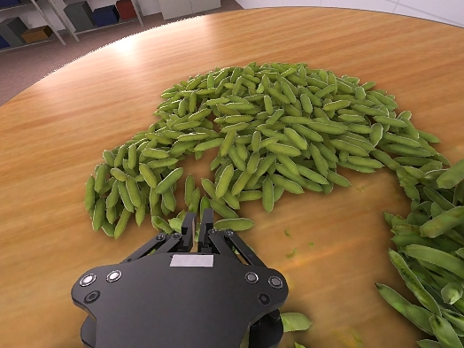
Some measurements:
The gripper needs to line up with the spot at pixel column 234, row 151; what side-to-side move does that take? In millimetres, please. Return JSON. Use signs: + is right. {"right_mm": 33}
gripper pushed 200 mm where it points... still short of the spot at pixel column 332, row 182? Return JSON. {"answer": false}
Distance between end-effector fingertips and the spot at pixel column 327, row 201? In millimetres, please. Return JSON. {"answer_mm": 165}
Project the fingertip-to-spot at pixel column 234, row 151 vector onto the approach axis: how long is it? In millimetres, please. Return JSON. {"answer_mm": 112}
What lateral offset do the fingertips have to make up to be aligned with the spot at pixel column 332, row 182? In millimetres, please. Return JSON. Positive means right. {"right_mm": 154}
